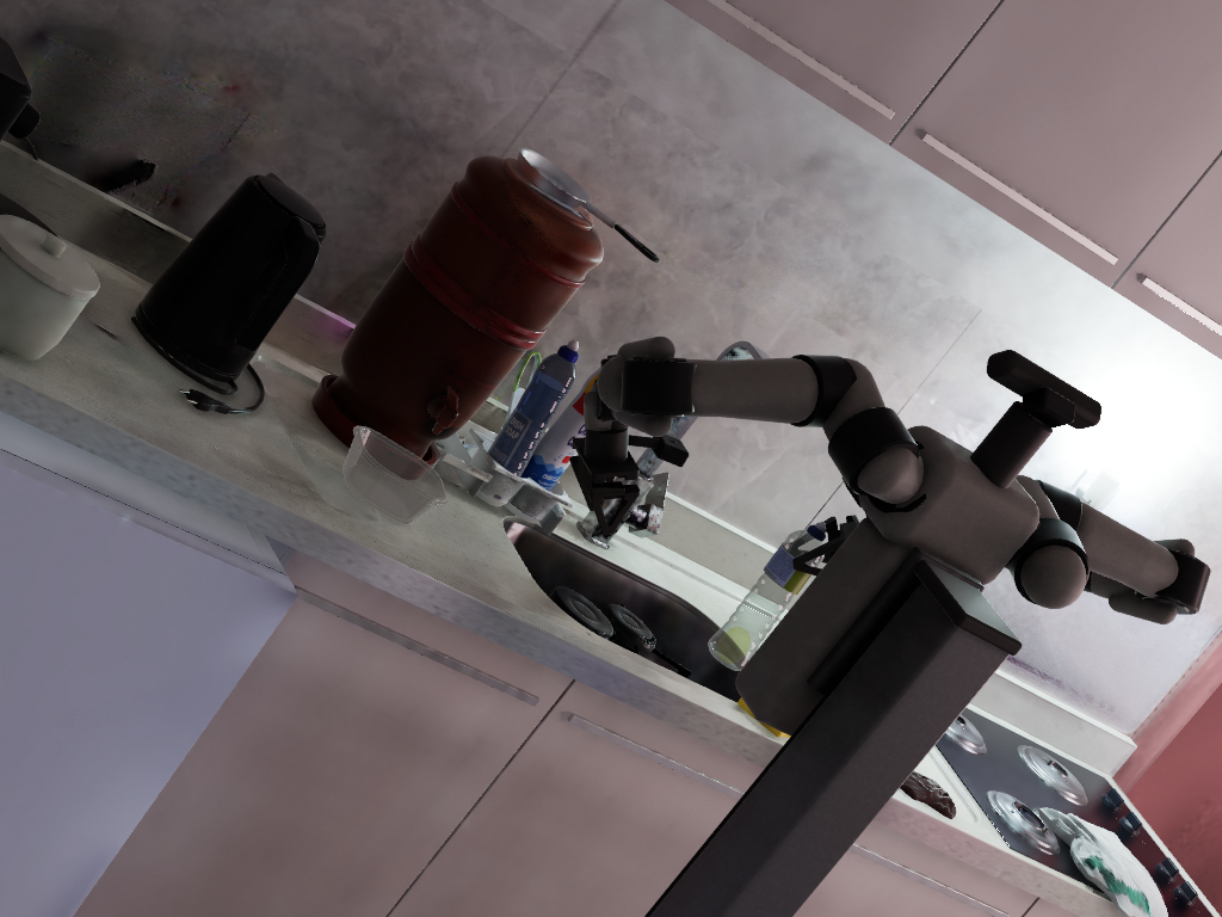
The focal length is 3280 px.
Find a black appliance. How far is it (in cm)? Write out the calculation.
Pixel: (228, 279)
Edge pixels: (181, 349), (298, 194)
Size in the image = √((298 - 181)² + (349 - 194)²) = 194 px
Physical size ≈ 24.7 cm
Distance = focal length × physical size / size in the image = 3280 × 24.7 / 194 = 417.6 cm
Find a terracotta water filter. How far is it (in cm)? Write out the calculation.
Pixel: (421, 387)
Edge pixels: (361, 315), (480, 407)
Size in the image = √((480 - 361)² + (407 - 315)²) = 150 px
Physical size ≈ 20.0 cm
Distance = focal length × physical size / size in the image = 3280 × 20.0 / 150 = 437.3 cm
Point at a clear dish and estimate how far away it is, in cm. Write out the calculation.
Pixel: (384, 474)
Edge pixels: (348, 453), (436, 507)
Size in the image = √((436 - 348)² + (507 - 453)²) = 103 px
Physical size ≈ 13.3 cm
Distance = focal length × physical size / size in the image = 3280 × 13.3 / 103 = 423.5 cm
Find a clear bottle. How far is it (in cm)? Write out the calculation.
Pixel: (736, 653)
Edge pixels: (720, 662), (813, 537)
Size in the image = √((813 - 720)² + (662 - 537)²) = 156 px
Physical size ≈ 21.6 cm
Distance = focal length × physical size / size in the image = 3280 × 21.6 / 156 = 454.2 cm
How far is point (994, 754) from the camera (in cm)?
511.5
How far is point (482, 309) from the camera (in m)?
4.25
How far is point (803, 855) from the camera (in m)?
4.00
